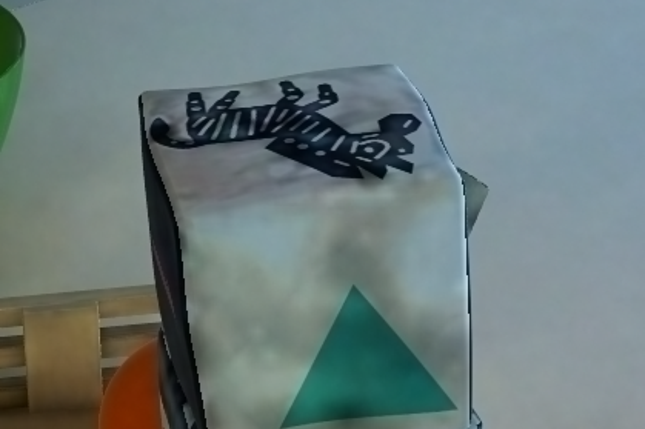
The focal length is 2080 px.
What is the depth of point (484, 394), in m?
0.89
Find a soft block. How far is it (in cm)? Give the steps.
Position in the image: (279, 345)
Edge pixels: (155, 279), (467, 242)
Apparent size = √((467 - 155)² + (279 - 242)²) = 314 px
Actual size ≈ 8.6 cm
Distance = focal length × actual size / apparent size = 2080 × 8.6 / 314 = 57.0 cm
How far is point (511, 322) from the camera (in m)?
0.94
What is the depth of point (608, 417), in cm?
88.0
